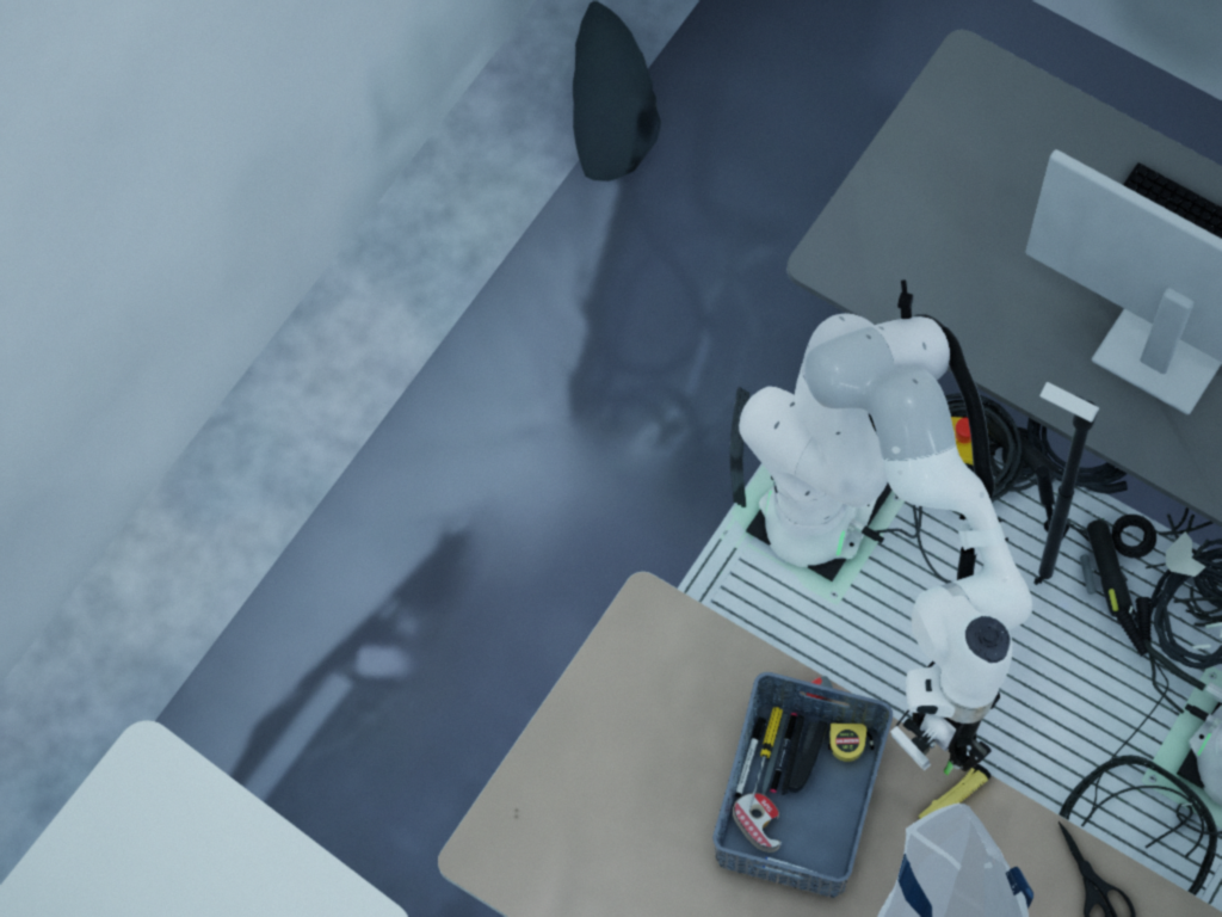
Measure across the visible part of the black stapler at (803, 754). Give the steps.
Physical span: about 11.7 cm
Endpoints: (795, 792), (812, 722)
Span in the image = sqrt((812 - 795)^2 + (792 - 722)^2) = 72 px
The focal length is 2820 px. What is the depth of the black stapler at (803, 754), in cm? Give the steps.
Distance from the camera = focal length * physical span / span in the image = 2820 * 11.7 / 72 = 458.2 cm
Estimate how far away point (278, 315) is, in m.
5.76
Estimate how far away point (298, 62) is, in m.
5.20
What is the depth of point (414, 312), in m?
5.81
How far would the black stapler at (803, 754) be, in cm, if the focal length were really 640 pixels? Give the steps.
Distance from the camera = focal length * physical span / span in the image = 640 * 11.7 / 72 = 104.0 cm
